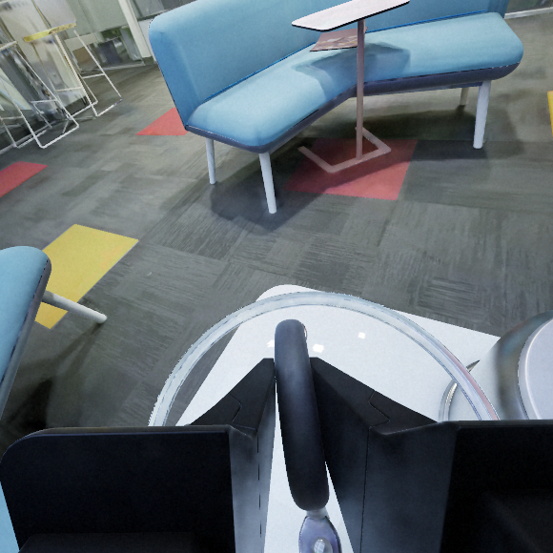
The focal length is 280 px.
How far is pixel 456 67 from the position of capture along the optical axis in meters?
1.35

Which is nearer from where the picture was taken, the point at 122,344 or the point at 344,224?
the point at 122,344

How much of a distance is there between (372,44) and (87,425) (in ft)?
7.06

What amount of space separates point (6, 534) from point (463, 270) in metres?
1.35

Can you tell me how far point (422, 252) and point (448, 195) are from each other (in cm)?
39.8

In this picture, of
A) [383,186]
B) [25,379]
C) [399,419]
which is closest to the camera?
[399,419]

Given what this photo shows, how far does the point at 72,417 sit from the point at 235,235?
99.8 centimetres

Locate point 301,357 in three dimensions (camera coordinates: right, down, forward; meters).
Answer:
(0.008, 0.027, 0.095)

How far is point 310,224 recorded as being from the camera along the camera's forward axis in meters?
1.40

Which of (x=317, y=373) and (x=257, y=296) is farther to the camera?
(x=257, y=296)

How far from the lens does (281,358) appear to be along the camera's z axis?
0.10 meters

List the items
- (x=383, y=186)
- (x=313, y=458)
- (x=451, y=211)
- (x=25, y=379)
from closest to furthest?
(x=313, y=458) → (x=25, y=379) → (x=451, y=211) → (x=383, y=186)

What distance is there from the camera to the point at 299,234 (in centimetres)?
136.9

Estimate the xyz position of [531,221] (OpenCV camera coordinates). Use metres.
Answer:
(1.002, -0.210, 1.199)

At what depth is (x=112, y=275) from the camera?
1.39 m

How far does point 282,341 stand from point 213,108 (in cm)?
157.0

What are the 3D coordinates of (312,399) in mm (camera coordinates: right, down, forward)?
(11, 38, 86)

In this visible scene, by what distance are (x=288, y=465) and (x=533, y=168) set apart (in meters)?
1.86

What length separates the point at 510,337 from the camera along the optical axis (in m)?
0.19

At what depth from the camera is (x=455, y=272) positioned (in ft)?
3.58

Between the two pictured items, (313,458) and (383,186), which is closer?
(313,458)

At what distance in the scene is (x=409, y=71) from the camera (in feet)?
4.58

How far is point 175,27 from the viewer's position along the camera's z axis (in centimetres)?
126.9
